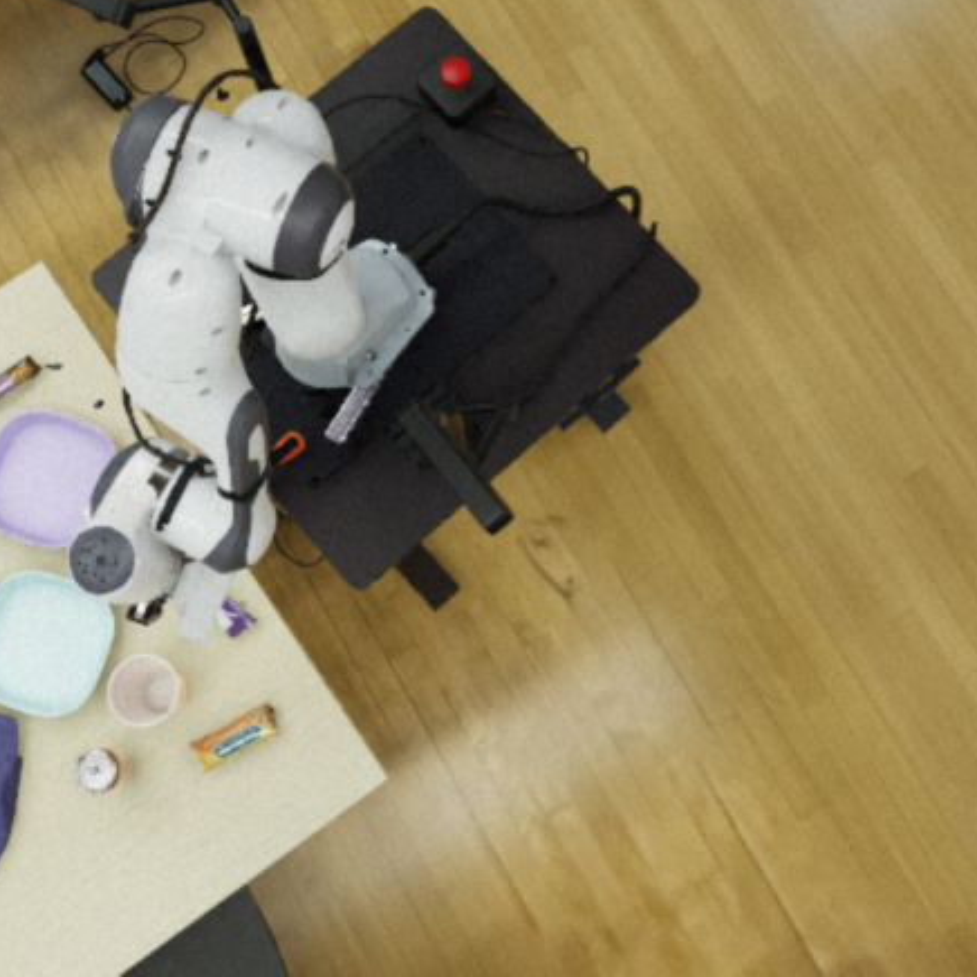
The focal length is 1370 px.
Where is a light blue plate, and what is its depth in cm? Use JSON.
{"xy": [43, 668], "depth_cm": 189.0}
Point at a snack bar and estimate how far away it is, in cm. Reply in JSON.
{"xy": [3, 384], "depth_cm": 194.4}
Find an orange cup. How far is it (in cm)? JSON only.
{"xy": [144, 698], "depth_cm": 188.3}
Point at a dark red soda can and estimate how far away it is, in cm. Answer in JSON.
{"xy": [106, 778], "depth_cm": 176.8}
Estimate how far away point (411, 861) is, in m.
2.53
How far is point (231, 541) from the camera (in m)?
1.41
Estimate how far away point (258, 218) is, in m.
1.17
